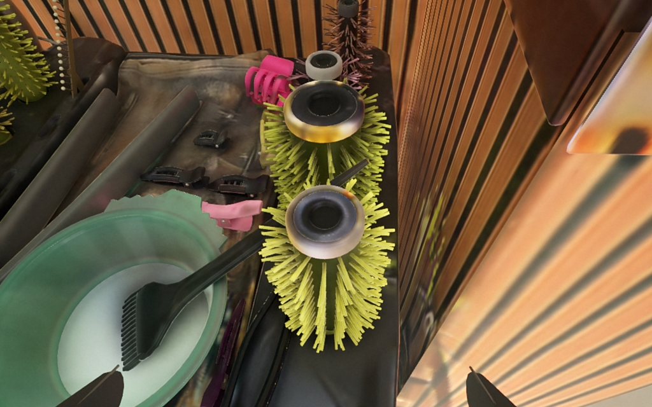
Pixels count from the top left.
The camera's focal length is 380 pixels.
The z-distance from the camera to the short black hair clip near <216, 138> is 0.343 m.
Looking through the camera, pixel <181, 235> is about 0.239 m away.
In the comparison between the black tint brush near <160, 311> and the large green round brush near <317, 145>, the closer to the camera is the large green round brush.
